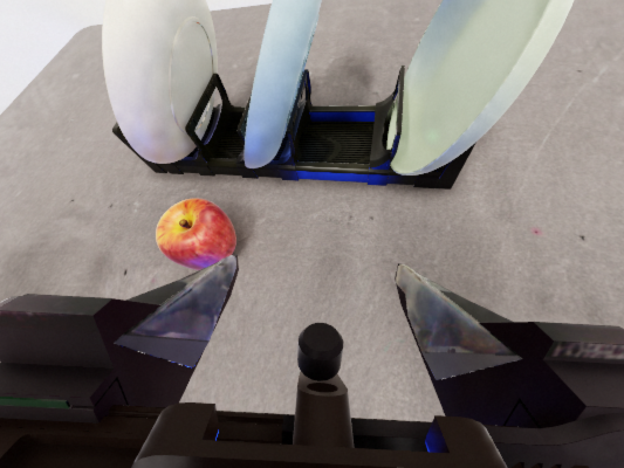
Estimate depth: the spot at (514, 398).
The camera is 0.066 metres from the spot at (514, 398).

Based on this photo, what's the distance between the spot at (508, 59) and the apple at (186, 242)?
About 0.294 metres apart.

Report the point-to-point distance between the blue plate at (278, 75) and the spot at (592, 48).
~0.463 metres

Do you think the blue plate at (278, 75) or the off-white plate at (171, 38) is closer to the camera?
The blue plate.

How much distance lies between the spot at (621, 81) and the off-white plate at (171, 38), point to point?
Roughly 0.518 metres in a straight line.

Is the apple at (186, 242) farther from the camera than the spot at (592, 48), or is it the other way around?
The spot at (592, 48), by depth.

